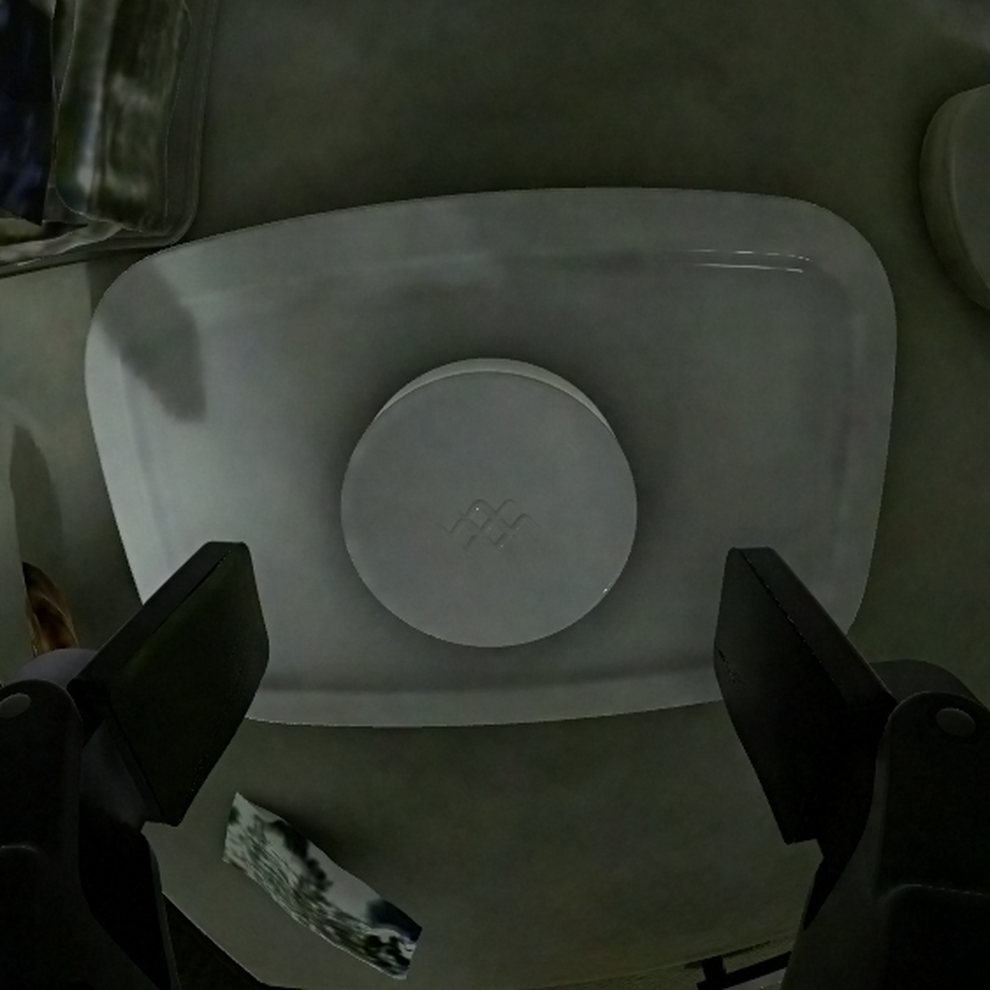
Which one, up or down in the camera frame, makes the tool point straight at the white patterned packet seen at (336, 913)? Reply in plain English. To point right at the white patterned packet seen at (336, 913), the image-frame shift for the gripper is down.
How far sideways must you move the gripper to be aligned with the white patterned packet seen at (336, 913)? Reply in plain English. With respect to the gripper tips, the lateral displacement of the white patterned packet seen at (336, 913) is 58 millimetres left.
Looking at the image, is the dark brown snack packet seen at (46, 604) situated on the gripper's left or right? Reply in plain English. Relative to my fingers, the dark brown snack packet seen at (46, 604) is on my left.
On which side, left or right, of the fingers is pixel (869, 62)? Reply in plain English. To bring the tool in line with pixel (869, 62), nudge it right.
Project the fingertip-to-dark brown snack packet seen at (46, 604) vector onto the approach axis: how long is it? Reply in plain English. The forward distance from the fingertips along the gripper's pointing direction to the dark brown snack packet seen at (46, 604) is 18 millimetres.
Still short of the white patterned packet seen at (336, 913) after the jaws advance 10 millimetres straight ahead? yes
